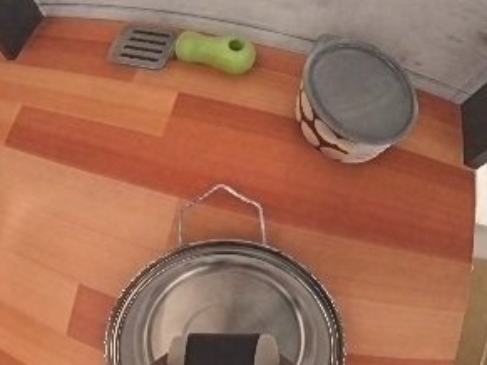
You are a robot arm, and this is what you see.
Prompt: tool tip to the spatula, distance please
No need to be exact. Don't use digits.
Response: seventeen centimetres

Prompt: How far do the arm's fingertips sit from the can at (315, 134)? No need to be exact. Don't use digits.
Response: eleven centimetres

